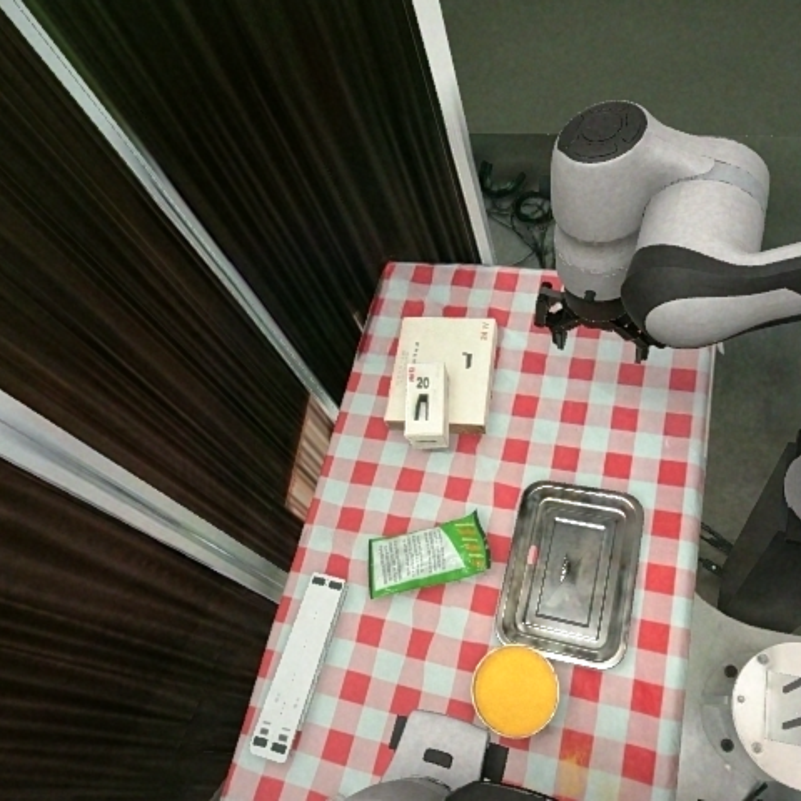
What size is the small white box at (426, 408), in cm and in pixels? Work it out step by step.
Real span ≈ 13.6 cm
Edges: (426, 362), (426, 448)
Span in pixels = 448 - 362 = 86 px
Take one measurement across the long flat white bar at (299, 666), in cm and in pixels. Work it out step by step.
Real span ≈ 6.2 cm
Edges: (280, 660), (320, 674)
Span in pixels = √((320 - 280)² + (674 - 660)²) = 42 px
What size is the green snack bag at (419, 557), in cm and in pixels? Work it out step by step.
Real span ≈ 18.6 cm
Edges: (369, 572), (487, 539)
Span in pixels = √((487 - 369)² + (572 - 539)²) = 123 px
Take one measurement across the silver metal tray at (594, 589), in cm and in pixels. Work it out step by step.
Real span ≈ 25.4 cm
Edges: (555, 660), (590, 487)
Span in pixels = √((590 - 555)² + (660 - 487)²) = 177 px
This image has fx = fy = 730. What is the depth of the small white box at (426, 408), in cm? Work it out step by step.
Distance = focal length × real span / span in pixels = 730 × 13.6 / 86 = 115.4 cm
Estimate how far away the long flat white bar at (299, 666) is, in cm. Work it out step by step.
Distance = focal length × real span / span in pixels = 730 × 6.2 / 42 = 107.8 cm
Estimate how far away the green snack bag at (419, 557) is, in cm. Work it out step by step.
Distance = focal length × real span / span in pixels = 730 × 18.6 / 123 = 110.4 cm
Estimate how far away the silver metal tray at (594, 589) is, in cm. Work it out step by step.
Distance = focal length × real span / span in pixels = 730 × 25.4 / 177 = 104.8 cm
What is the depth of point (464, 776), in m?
0.528
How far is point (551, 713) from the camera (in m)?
0.940
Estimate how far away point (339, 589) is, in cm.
109.9
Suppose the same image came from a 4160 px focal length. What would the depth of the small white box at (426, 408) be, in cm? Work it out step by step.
Distance = focal length × real span / span in pixels = 4160 × 13.6 / 86 = 657.9 cm
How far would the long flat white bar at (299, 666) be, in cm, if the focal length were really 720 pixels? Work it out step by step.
Distance = focal length × real span / span in pixels = 720 × 6.2 / 42 = 106.3 cm
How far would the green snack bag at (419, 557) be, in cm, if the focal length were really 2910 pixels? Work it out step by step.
Distance = focal length × real span / span in pixels = 2910 × 18.6 / 123 = 440.0 cm
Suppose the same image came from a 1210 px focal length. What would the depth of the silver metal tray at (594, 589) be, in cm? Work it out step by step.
Distance = focal length × real span / span in pixels = 1210 × 25.4 / 177 = 173.6 cm
